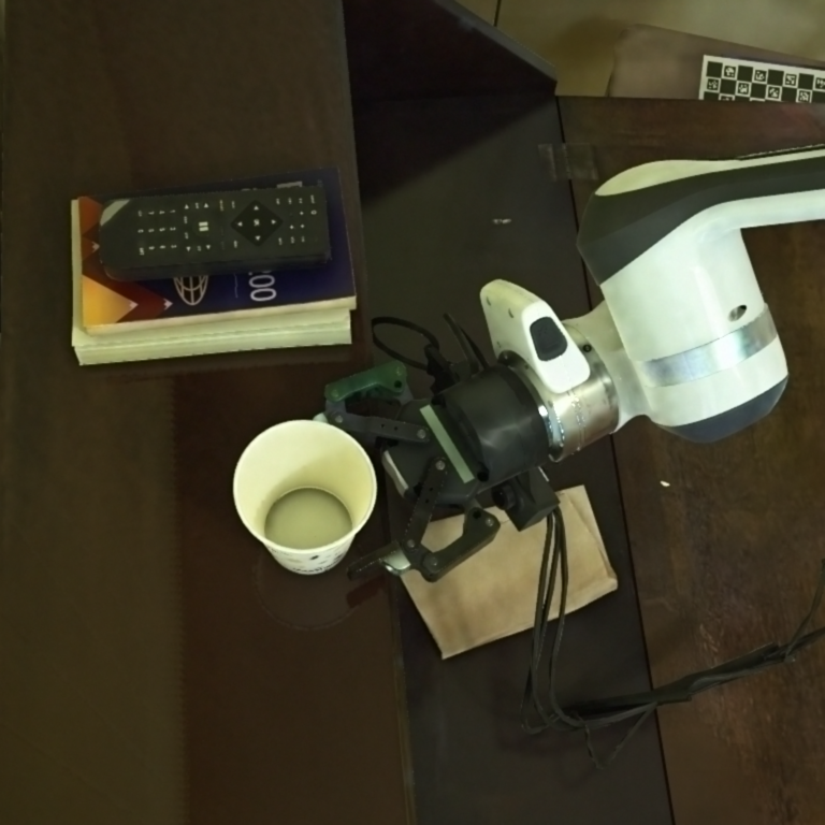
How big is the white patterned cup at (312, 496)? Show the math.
True span ≈ 9.0 cm
Opposite edges: (254, 438), (353, 537)
Span in the image = √((353 − 254)² + (537 − 438)²) = 140 px
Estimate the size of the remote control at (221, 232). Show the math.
True span ≈ 15.9 cm
Opposite edges: (99, 241), (327, 225)
Span in the image = √((327 − 99)² + (241 − 225)²) = 229 px
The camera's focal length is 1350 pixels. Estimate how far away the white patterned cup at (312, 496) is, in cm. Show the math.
Depth = focal length × true span ÷ span in the image = 1350 × 9.0 ÷ 140 = 86.8 cm
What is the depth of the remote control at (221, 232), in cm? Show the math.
Depth = focal length × true span ÷ span in the image = 1350 × 15.9 ÷ 229 = 93.7 cm
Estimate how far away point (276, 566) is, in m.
0.94
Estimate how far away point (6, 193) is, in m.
1.03
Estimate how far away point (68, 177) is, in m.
1.04
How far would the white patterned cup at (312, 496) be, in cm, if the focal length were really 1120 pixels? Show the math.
Depth = focal length × true span ÷ span in the image = 1120 × 9.0 ÷ 140 = 72.0 cm
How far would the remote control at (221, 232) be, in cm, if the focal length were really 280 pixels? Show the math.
Depth = focal length × true span ÷ span in the image = 280 × 15.9 ÷ 229 = 19.4 cm
